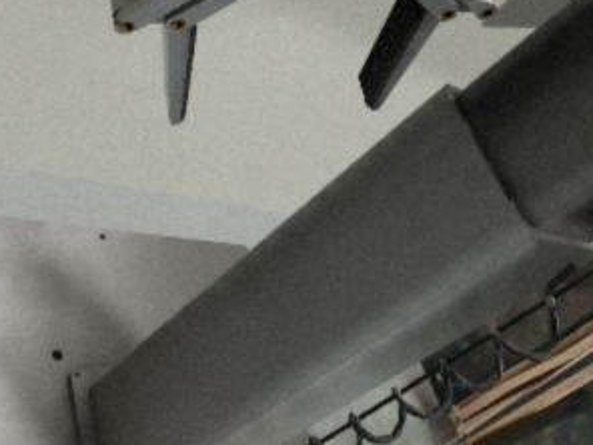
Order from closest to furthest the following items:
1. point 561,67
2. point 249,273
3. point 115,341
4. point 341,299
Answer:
point 561,67, point 341,299, point 249,273, point 115,341

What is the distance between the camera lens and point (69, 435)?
0.79 m

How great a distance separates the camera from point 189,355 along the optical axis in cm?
69.9

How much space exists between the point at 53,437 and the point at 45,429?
0.01 metres

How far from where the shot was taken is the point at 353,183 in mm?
575

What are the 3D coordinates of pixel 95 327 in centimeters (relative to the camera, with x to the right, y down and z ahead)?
(-25.2, 13.0, 89.0)

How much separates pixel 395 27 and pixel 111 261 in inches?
28.77

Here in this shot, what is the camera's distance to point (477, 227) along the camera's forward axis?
491mm

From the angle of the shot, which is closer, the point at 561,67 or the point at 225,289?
the point at 561,67

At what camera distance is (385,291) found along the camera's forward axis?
541mm

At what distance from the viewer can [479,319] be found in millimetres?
605

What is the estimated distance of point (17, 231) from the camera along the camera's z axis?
2.914 feet

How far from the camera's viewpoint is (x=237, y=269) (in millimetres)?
664

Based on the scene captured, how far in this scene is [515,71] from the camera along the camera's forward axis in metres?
0.49

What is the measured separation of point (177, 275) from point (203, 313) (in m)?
0.35

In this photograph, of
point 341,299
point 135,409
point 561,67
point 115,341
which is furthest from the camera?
point 115,341

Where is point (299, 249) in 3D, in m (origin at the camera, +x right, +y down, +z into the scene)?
(0.003, 0.022, 0.610)

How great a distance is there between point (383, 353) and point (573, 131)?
0.24m

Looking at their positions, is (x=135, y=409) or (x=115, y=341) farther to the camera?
(x=115, y=341)

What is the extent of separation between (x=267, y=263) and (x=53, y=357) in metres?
0.34

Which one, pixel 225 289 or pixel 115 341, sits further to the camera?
pixel 115 341

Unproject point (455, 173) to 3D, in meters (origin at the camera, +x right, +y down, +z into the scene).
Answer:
(0.116, -0.037, 0.508)

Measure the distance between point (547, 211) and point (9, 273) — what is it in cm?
64.2
